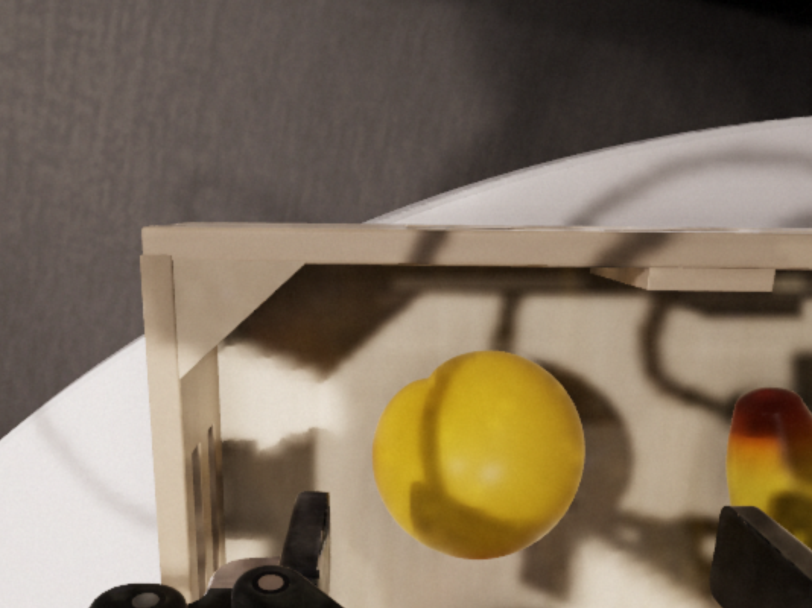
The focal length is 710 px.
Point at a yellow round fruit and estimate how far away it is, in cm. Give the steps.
Pixel: (519, 437)
Edges: (389, 513), (572, 401)
Span in pixels = √((572 − 389)² + (513 − 401)²) = 215 px
Real span ≈ 5.9 cm
Distance = focal length × real span ÷ span in pixels = 710 × 5.9 ÷ 215 = 19.5 cm
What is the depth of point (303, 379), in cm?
23.5
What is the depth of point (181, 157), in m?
0.941
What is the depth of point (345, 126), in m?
0.921
